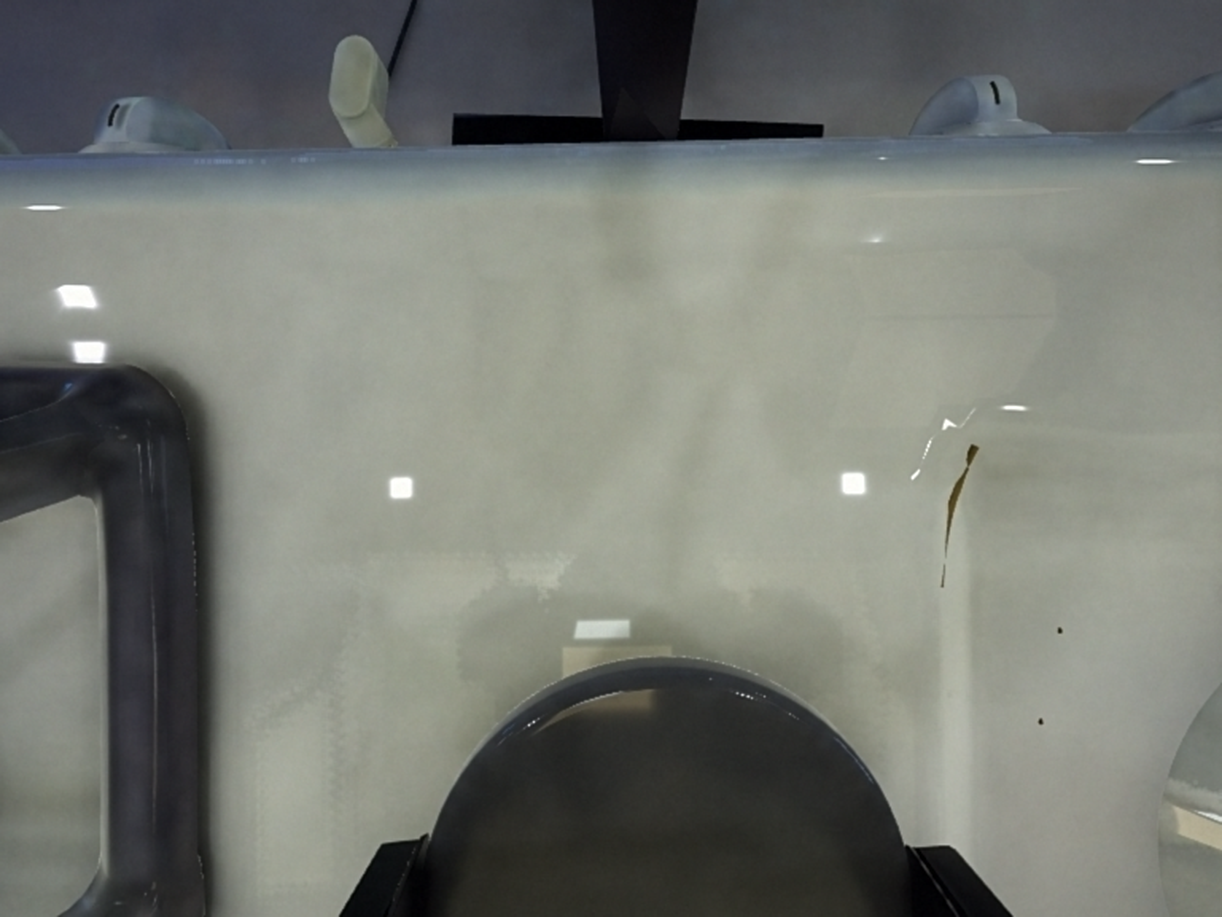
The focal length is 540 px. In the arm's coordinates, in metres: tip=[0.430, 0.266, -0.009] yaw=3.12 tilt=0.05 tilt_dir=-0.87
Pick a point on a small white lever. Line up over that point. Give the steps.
Small white lever: at (365, 110)
Spot straight below the gripper: (651, 772)
Offset right in the picture ~ -0.109 m
Offset up in the picture ~ 0.205 m
Picture right, in the arm's axes = (cos(yaw), sin(yaw)) = (cos(3.12), sin(3.12)) = (-1.000, 0.022)
Picture up, in the arm's axes = (-sin(yaw), cos(yaw)) = (-0.022, -1.000)
Move = offset right * picture right + offset up * picture up = -0.109 * (-1.000, 0.022) + 0.205 * (-0.022, -1.000) = (0.104, -0.207) m
New position = tip + move = (0.430, 0.266) + (0.104, -0.207) = (0.534, 0.059) m
Length of the move = sqrt(0.104**2 + (-0.207)**2) = 0.232 m
Lined up already (within 0.02 m)? 0.232 >= 0.02, so no
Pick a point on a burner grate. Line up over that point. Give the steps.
Burner grate: at (148, 868)
Spot straight below the gripper: (651, 772)
Offset right in the picture ~ -0.101 m
Offset up in the picture ~ -0.015 m
Picture right, in the arm's axes = (cos(yaw), sin(yaw)) = (cos(3.12), sin(3.12)) = (-1.000, 0.022)
Picture up, in the arm's axes = (-sin(yaw), cos(yaw)) = (-0.022, -1.000)
Move = offset right * picture right + offset up * picture up = -0.101 * (-1.000, 0.022) + (-0.015) * (-0.022, -1.000) = (0.101, 0.013) m
New position = tip + move = (0.430, 0.266) + (0.101, 0.013) = (0.531, 0.279) m
Length of the move = sqrt(0.101**2 + 0.013**2) = 0.102 m
Lined up already (within 0.02 m)? 0.102 >= 0.02, so no
